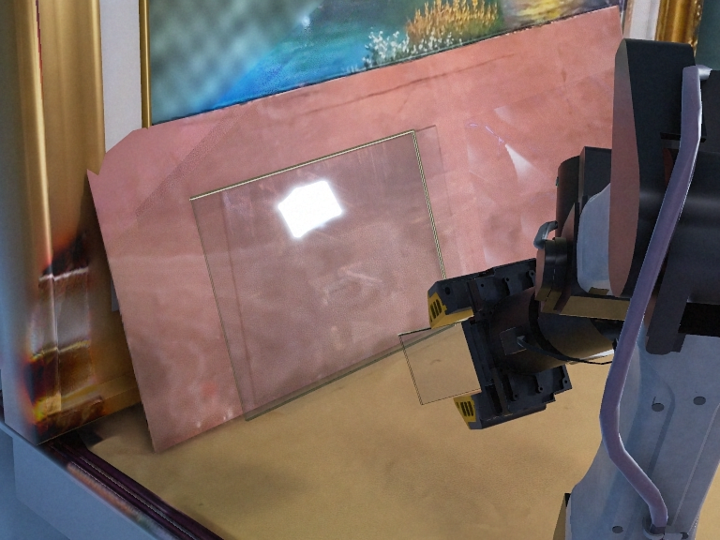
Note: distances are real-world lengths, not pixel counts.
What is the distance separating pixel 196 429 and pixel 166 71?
27.8 centimetres

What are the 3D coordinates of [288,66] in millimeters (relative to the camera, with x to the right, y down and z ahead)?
(-59, -169, 1102)

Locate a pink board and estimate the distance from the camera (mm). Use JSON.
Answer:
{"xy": [146, 281], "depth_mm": 1010}

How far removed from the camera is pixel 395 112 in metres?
1.186

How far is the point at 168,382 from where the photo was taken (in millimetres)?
1024

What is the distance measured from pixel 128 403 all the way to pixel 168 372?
2.27 inches

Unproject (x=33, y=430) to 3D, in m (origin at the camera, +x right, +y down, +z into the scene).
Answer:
(-0.248, 0.122, 1.010)

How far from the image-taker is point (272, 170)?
3.581 feet

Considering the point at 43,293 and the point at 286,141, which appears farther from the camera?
the point at 286,141

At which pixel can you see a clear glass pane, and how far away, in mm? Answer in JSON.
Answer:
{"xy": [369, 235], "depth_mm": 1161}

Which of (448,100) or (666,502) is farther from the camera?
(448,100)

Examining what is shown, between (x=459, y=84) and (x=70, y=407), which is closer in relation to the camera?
(x=70, y=407)

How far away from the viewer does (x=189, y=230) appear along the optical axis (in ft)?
3.399

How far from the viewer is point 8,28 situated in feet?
2.872

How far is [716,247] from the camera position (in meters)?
0.514

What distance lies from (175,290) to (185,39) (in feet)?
0.629

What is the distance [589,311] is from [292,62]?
423 mm

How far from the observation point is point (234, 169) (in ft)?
3.495

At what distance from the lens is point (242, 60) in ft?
3.491
